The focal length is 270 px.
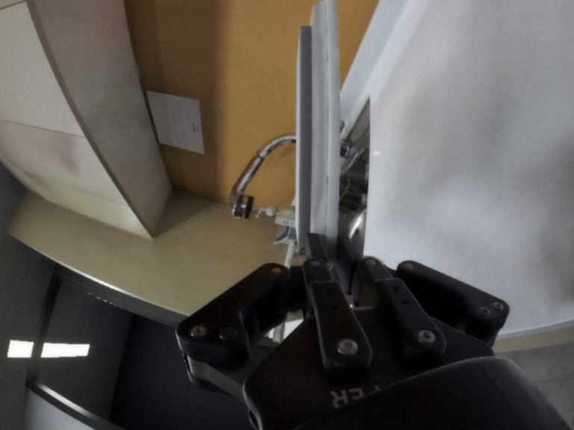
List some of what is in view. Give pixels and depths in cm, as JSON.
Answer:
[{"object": "sink faucet", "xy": [241, 202], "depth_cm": 62.2}, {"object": "grey rectangular slab", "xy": [321, 124], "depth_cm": 15.1}]

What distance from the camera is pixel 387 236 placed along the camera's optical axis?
12.72 inches

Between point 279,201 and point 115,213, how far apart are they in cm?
78.0

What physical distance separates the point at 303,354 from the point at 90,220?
5.197 feet

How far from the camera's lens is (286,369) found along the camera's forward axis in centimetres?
6.7

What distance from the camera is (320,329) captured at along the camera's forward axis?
7.7 cm

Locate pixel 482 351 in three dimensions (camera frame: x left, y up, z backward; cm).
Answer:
(-6.4, -4.5, -6.6)

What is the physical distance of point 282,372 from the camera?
66mm

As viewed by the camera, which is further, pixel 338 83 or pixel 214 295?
pixel 214 295

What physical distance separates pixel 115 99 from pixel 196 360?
0.855 metres

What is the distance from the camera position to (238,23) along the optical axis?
1.822ft

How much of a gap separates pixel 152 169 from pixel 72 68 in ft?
2.256

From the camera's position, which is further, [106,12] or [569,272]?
[106,12]

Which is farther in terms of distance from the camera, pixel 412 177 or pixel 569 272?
pixel 412 177

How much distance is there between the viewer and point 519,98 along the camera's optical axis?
13.5cm

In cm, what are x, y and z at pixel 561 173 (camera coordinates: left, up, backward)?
(-15.5, 2.3, -9.7)

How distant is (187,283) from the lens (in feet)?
3.986

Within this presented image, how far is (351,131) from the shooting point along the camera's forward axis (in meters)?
0.680
